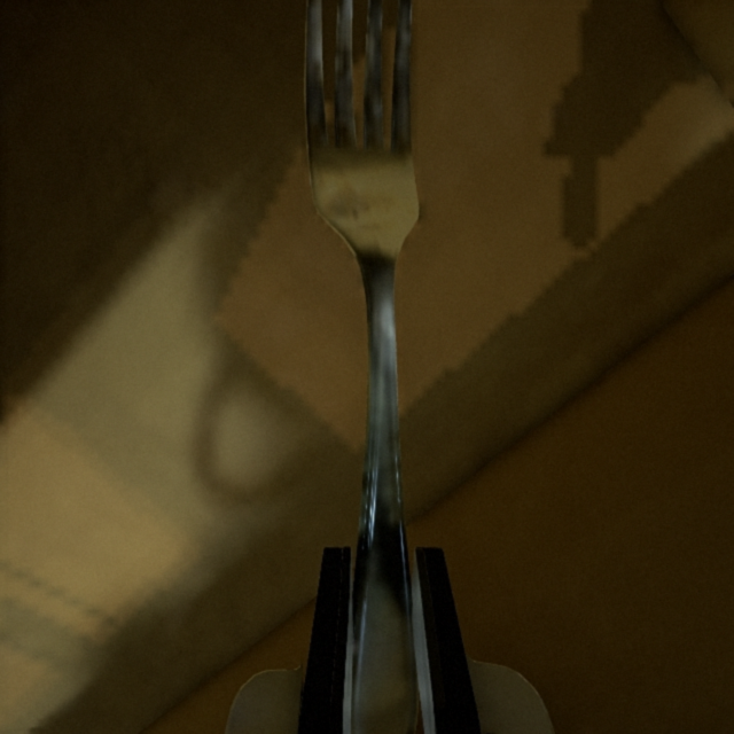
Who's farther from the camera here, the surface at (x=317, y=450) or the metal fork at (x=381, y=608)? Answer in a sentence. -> The surface at (x=317, y=450) sits farther back.
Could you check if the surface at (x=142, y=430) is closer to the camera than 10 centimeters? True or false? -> False.
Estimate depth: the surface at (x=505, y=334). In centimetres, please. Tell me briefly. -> About 19.4 centimeters from the camera.
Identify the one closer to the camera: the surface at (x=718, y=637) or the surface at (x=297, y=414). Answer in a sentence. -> The surface at (x=718, y=637) is nearer.
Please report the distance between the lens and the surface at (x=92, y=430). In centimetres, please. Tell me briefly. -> Maybe 22.1 centimeters.
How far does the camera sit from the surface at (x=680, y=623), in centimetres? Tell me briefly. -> Approximately 9.6 centimeters.
